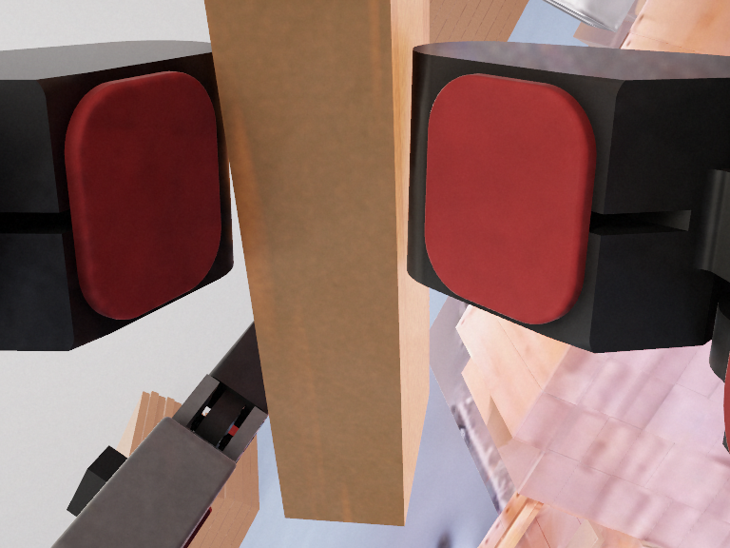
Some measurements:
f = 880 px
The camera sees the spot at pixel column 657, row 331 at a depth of 125 mm.
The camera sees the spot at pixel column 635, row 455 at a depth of 638 mm.
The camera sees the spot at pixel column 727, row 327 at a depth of 119 mm.
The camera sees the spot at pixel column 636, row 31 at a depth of 693 mm.
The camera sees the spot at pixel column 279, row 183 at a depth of 147 mm.
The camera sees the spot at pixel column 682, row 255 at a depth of 121 mm.
